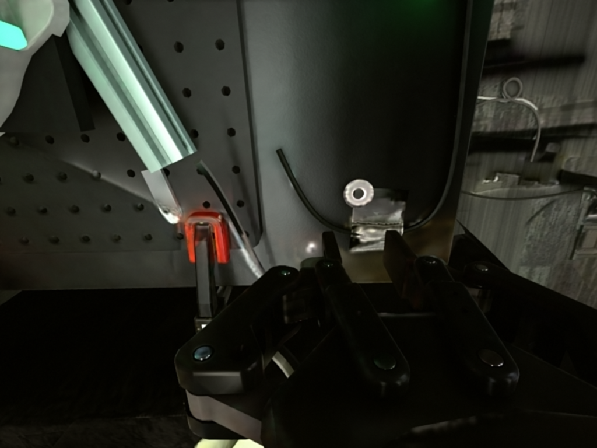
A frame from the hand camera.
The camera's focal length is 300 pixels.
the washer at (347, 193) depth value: 0.22 metres
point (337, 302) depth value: 0.09 metres
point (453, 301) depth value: 0.09 metres
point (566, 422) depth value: 0.04 metres
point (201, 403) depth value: 0.08 metres
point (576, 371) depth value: 0.08 metres
